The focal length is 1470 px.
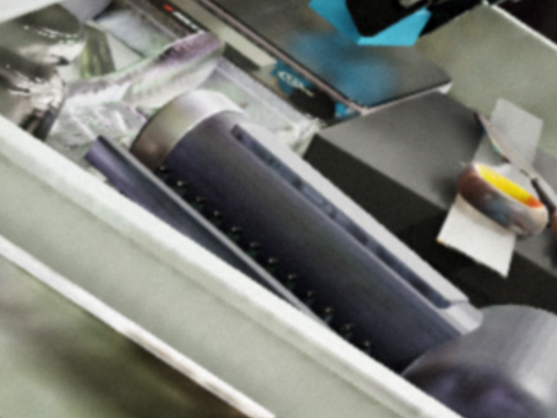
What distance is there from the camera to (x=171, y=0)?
62.5 cm

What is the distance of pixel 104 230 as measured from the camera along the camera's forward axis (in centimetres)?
34.2

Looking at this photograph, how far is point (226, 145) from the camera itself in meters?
0.439

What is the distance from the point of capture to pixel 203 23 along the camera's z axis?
621 millimetres

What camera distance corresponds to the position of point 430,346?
1.333ft

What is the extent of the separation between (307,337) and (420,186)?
0.219 metres

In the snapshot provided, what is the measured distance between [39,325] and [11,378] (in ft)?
0.051

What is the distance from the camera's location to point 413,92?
699 millimetres

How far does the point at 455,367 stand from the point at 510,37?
18.11 inches

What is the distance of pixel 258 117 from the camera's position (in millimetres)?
599

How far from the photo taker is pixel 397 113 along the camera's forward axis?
2.096 ft

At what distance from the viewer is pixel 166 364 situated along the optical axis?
0.329 metres

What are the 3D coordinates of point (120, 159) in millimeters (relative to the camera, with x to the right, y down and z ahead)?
(-46, -14, 428)

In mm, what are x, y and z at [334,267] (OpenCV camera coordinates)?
(16, 17, 419)

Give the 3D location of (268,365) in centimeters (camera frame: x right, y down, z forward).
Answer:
(-0.2, 3.6, 34.2)

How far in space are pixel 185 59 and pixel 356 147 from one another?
0.236ft
